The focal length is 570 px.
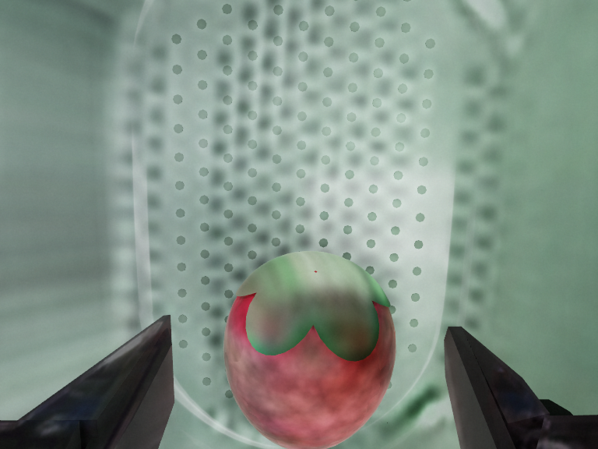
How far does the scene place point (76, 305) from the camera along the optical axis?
16.2 cm

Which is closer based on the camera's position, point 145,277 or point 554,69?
point 554,69

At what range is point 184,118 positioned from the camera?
0.174 m

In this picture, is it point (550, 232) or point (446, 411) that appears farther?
point (446, 411)

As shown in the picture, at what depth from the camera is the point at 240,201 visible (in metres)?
0.179

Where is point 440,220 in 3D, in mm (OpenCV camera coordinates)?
(45, -1, 180)

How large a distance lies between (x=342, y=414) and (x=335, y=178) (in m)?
0.071

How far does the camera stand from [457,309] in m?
0.184

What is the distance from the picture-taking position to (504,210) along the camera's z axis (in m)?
0.169

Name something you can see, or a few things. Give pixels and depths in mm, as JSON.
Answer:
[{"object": "red strawberry", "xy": [332, 380], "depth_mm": 138}]

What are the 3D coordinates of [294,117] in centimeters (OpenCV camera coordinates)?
(-0.1, -3.3, 17.4)

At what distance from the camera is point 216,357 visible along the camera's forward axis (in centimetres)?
18.9

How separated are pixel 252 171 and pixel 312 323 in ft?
0.194

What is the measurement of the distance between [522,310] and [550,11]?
0.263 feet

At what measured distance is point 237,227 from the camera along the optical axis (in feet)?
0.593

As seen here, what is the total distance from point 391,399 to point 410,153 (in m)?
0.083

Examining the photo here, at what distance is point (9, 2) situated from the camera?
128 mm

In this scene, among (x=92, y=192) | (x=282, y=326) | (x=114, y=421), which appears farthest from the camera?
(x=92, y=192)
